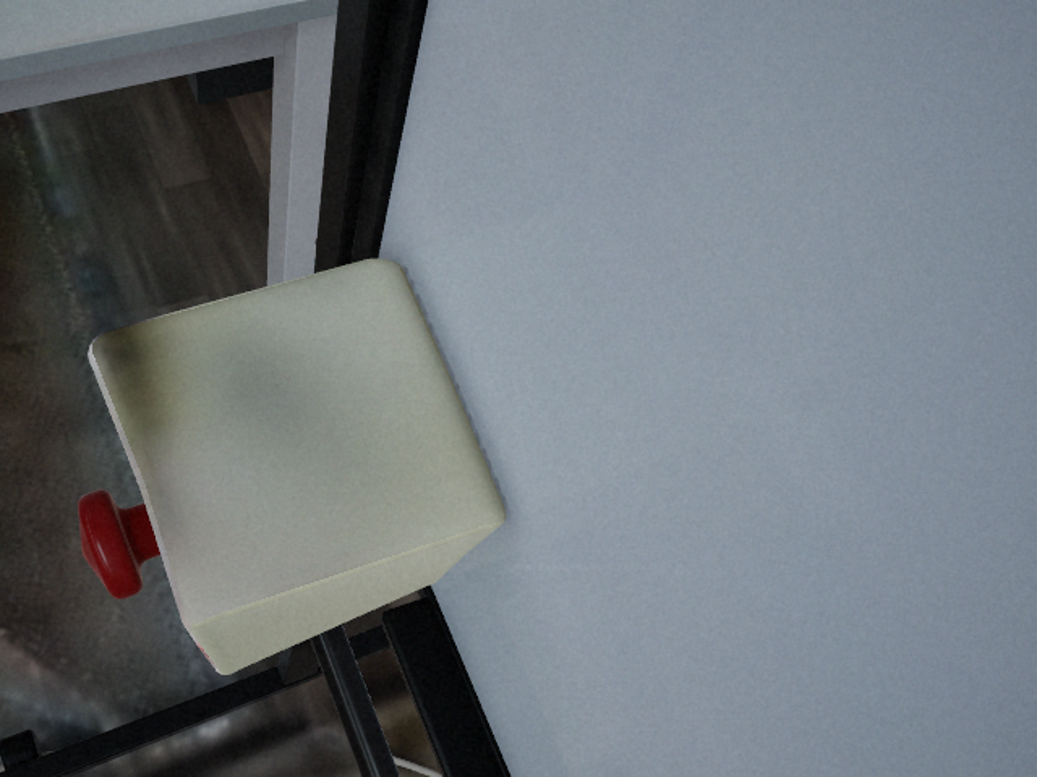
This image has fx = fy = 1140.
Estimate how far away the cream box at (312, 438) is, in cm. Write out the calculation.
Physical size ~ 12.2 cm
Endpoints: (81, 540), (450, 378)
Size in pixels = sqrt((450 - 81)**2 + (540 - 378)**2) = 403 px
Distance = focal length * physical size / size in pixels = 1140 * 12.2 / 403 = 34.5 cm
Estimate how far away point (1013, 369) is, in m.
0.143
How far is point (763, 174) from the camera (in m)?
0.178
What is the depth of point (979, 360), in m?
0.148
